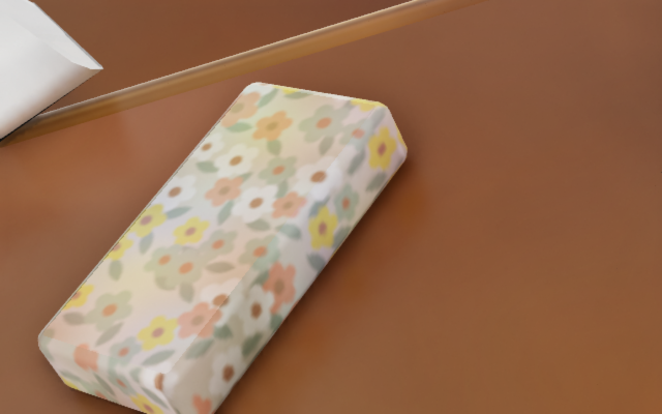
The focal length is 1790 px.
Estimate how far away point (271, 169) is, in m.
0.495
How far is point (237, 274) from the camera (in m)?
0.468
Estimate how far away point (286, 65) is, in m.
0.565
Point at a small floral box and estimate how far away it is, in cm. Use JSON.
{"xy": [244, 222], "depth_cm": 48.2}
